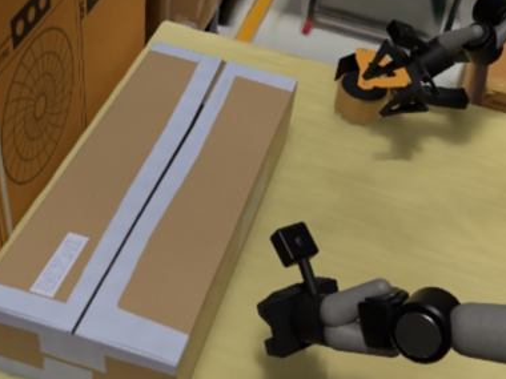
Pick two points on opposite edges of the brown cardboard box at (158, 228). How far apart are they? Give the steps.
Physical span: about 28.4 cm
Edges: (51, 186), (238, 261)
Span in pixels = sqrt((238 - 51)^2 + (261 - 186)^2) = 201 px
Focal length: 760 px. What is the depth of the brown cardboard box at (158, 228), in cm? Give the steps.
Depth = focal length * physical span / span in pixels = 760 * 28.4 / 201 = 107.4 cm
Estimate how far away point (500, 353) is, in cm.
70.9
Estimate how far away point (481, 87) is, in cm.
185.0
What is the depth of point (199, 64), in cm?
129.8
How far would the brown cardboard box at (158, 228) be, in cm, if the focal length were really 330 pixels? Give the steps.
Depth = focal length * physical span / span in pixels = 330 * 28.4 / 201 = 46.6 cm
